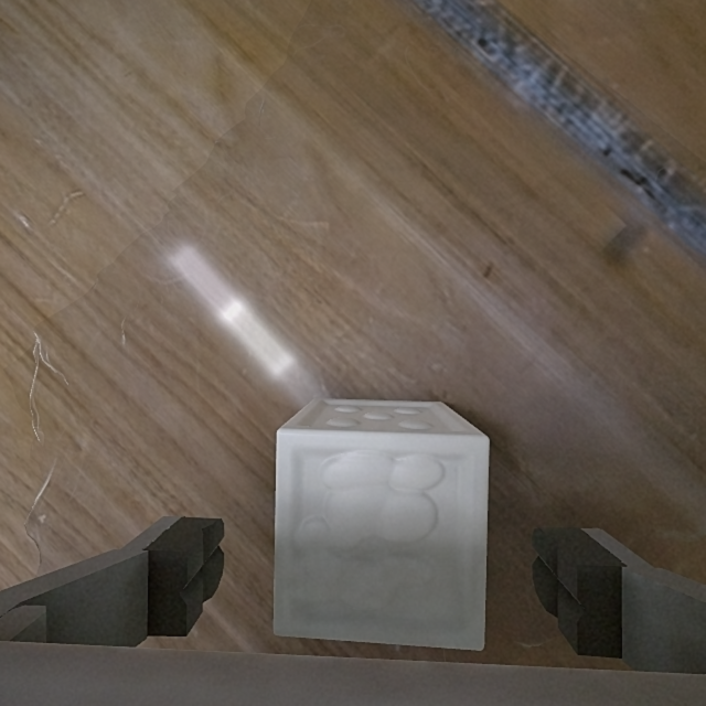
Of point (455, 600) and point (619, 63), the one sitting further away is point (619, 63).
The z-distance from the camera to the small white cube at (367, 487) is 8 centimetres.
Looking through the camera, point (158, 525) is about 8 centimetres away.
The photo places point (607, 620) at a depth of 6 centimetres.
